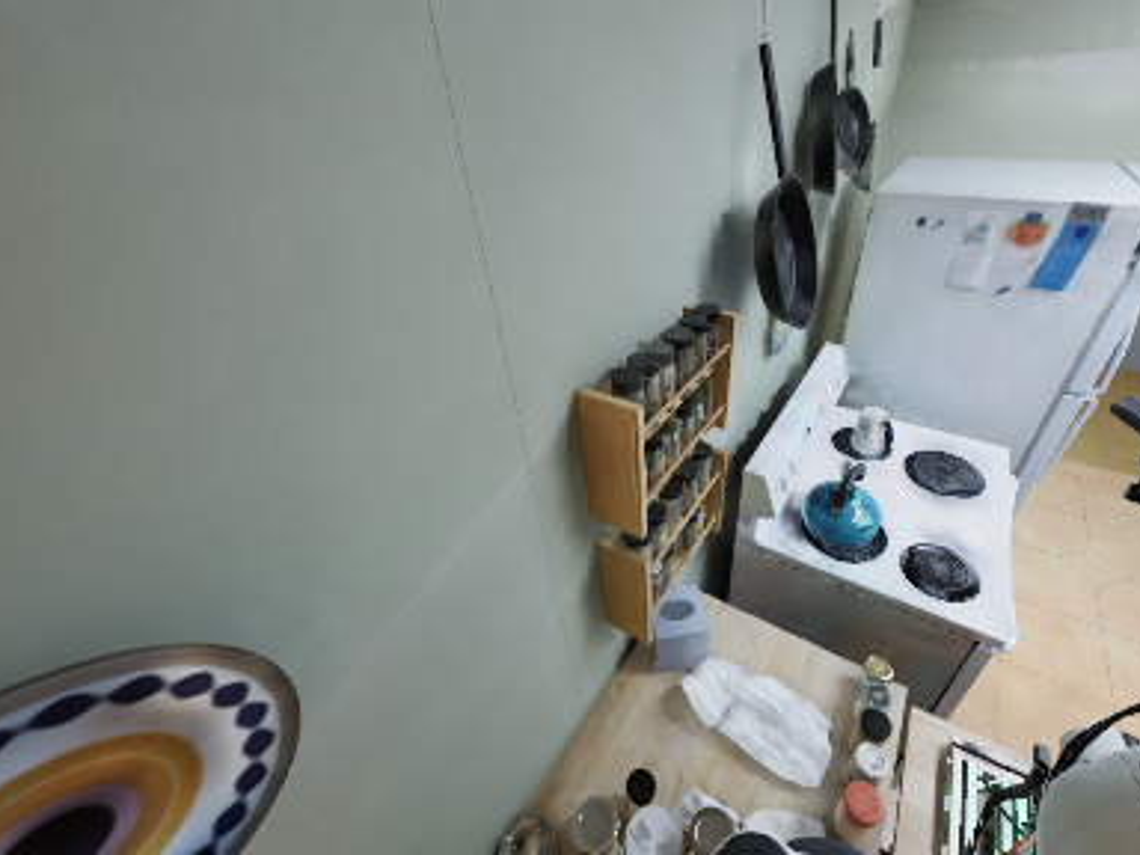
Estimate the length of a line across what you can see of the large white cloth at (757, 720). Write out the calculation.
Actual span: about 15.5 cm
Edge pixels: (739, 747), (783, 684)
Span in pixels = sqrt((783 - 739)^2 + (747 - 684)^2) = 77 px
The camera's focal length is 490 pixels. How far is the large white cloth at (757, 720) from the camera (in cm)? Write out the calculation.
Depth = focal length * actual span / span in pixels = 490 * 15.5 / 77 = 98.6 cm
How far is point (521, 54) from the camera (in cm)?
42.4
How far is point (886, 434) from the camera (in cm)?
153.3
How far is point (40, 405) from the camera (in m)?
0.243
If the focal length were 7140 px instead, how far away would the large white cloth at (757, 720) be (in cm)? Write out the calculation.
Depth = focal length * actual span / span in pixels = 7140 * 15.5 / 77 = 1437.3 cm
